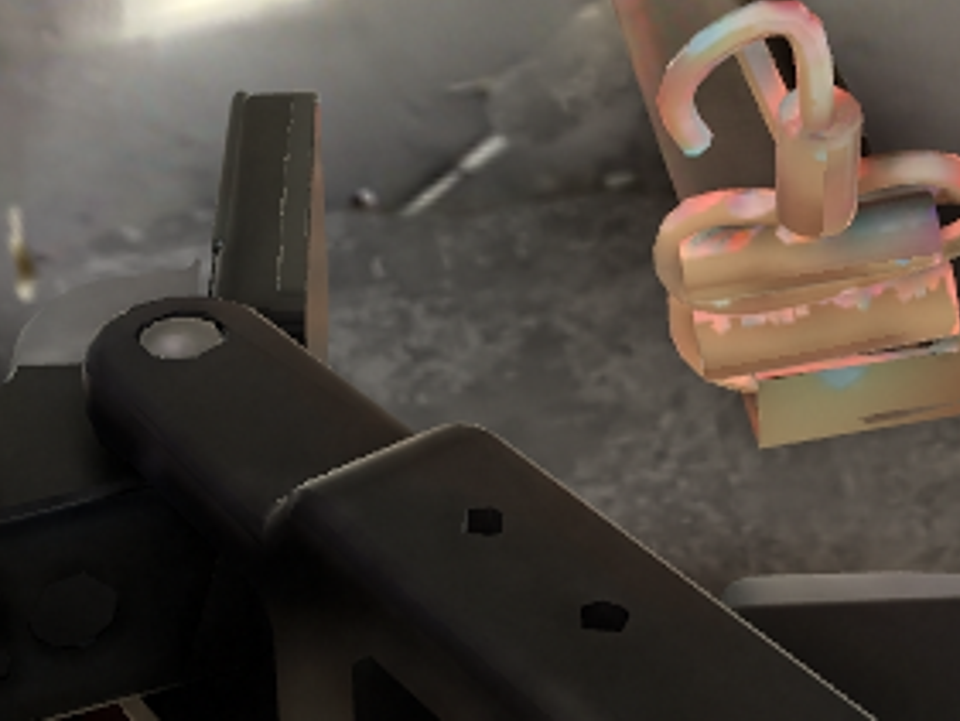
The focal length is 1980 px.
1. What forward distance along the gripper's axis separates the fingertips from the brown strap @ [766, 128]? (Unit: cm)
19.1 cm
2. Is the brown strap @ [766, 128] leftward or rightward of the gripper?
right
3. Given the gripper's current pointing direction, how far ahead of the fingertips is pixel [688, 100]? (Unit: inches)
6.2 in
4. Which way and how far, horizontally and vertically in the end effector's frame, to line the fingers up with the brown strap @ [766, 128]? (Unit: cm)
right: 3.7 cm; down: 9.0 cm
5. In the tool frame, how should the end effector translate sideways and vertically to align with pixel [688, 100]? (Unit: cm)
right: 1.7 cm; down: 6.8 cm
